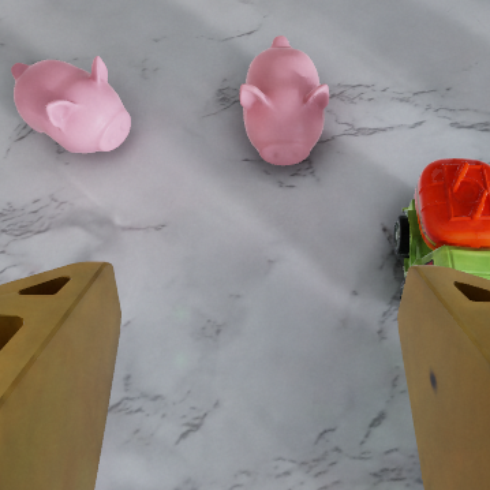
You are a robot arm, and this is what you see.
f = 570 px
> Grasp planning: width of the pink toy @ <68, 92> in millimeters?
roughly 41 mm
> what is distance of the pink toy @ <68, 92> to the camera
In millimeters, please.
Maybe 216 mm.
